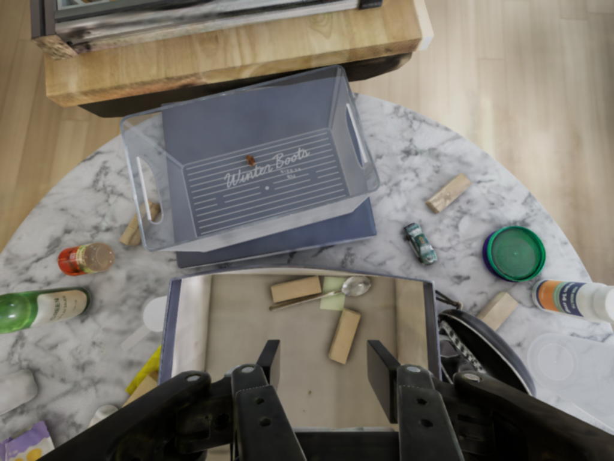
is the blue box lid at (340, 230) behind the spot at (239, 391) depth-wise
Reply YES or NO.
YES
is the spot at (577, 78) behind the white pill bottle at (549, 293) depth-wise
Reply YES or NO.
YES
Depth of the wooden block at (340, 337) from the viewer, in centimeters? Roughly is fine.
37
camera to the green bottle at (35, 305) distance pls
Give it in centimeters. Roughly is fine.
31
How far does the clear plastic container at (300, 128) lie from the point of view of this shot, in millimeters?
371
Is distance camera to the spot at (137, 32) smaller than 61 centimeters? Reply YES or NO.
YES
